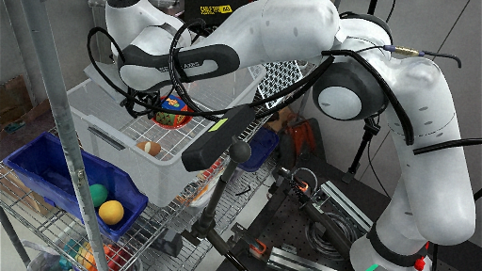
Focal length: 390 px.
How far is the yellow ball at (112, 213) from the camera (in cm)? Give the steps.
Real size ≈ 6.5 cm
Edge pixels: (105, 202), (118, 222)
Apparent size = √((118 − 105)² + (222 − 202)²) = 24 px
Depth = focal length × real size / apparent size = 390 × 6.5 / 24 = 105.6 cm
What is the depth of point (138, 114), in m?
0.90
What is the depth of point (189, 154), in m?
0.51
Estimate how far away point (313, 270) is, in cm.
99.7
